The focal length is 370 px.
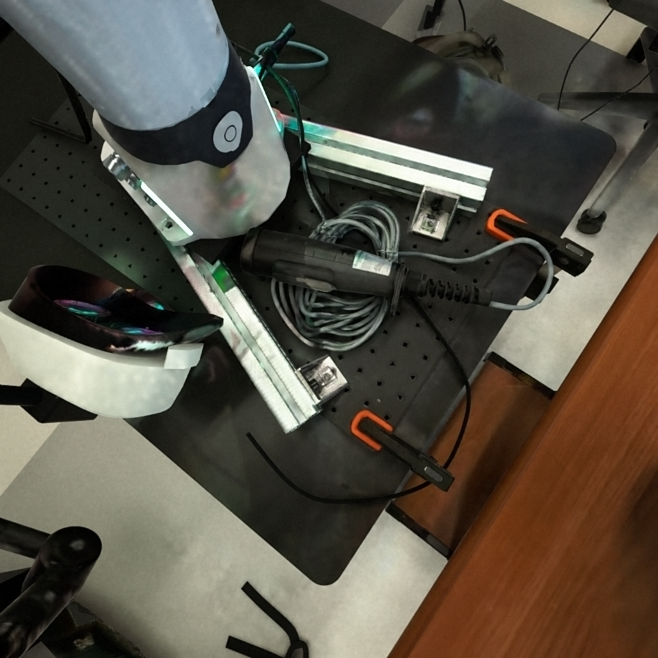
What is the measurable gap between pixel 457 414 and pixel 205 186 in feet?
2.944

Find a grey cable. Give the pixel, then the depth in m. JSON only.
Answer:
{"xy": [326, 232], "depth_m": 0.414}

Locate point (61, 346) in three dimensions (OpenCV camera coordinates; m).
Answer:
(-0.197, 0.013, 0.273)

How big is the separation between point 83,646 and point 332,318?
3.712ft

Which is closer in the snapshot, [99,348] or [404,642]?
[99,348]

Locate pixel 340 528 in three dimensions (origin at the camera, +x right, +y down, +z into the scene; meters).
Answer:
(0.012, 0.206, 0.383)

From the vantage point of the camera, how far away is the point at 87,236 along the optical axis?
18.56 inches

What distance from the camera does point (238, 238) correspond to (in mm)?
404

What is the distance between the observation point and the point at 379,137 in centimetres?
46.5

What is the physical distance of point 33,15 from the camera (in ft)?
0.597

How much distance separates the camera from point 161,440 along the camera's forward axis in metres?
0.420

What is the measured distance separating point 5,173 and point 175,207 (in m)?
0.346

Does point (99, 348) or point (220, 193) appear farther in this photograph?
point (220, 193)

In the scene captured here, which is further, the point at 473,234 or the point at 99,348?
the point at 473,234

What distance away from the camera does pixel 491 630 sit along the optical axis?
1.034ft

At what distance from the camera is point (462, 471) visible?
978mm

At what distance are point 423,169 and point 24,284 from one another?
392mm

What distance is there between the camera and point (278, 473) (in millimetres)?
353
